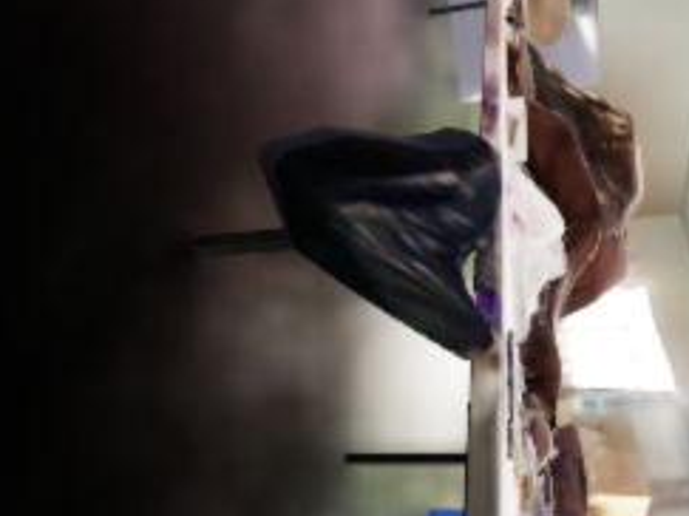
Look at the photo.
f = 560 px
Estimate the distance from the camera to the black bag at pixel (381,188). approximately 85.8 centimetres
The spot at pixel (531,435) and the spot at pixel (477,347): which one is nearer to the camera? the spot at pixel (477,347)
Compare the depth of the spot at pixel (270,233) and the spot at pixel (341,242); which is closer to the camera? the spot at pixel (341,242)
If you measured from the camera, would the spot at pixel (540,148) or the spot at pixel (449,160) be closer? the spot at pixel (449,160)
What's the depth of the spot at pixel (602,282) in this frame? approximately 139.7 centimetres
